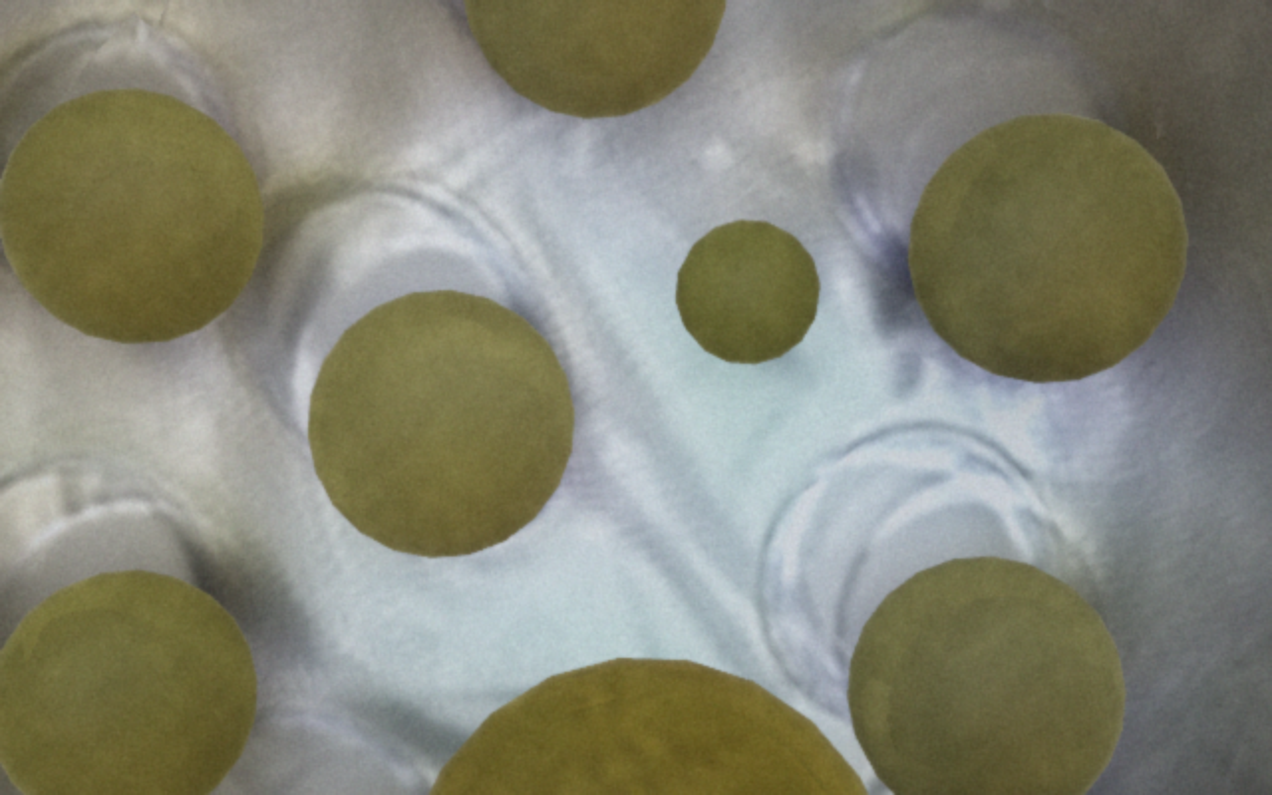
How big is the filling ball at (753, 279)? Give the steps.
Physical size ≈ 1.9 cm
Edge pixels: (715, 357), (780, 228)
Size in pixels = √((780 - 715)² + (357 - 228)²) = 144 px
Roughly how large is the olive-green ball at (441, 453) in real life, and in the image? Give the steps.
Physical size ≈ 3.5 cm
Edge pixels: (441, 290), (441, 556)
Size in pixels = 556 - 290 = 266 px
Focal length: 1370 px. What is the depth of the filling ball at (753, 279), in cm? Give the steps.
Distance from the camera = focal length × physical size / size in pixels = 1370 × 1.9 / 144 = 18.1 cm
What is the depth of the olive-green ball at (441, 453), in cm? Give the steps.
Distance from the camera = focal length × physical size / size in pixels = 1370 × 3.5 / 266 = 18.0 cm
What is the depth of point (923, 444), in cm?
20.2
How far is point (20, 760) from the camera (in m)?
0.173
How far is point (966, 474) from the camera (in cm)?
20.3
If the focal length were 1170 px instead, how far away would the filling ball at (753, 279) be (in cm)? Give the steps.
Distance from the camera = focal length × physical size / size in pixels = 1170 × 1.9 / 144 = 15.4 cm
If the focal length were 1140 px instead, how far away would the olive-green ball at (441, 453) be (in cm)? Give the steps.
Distance from the camera = focal length × physical size / size in pixels = 1140 × 3.5 / 266 = 15.0 cm
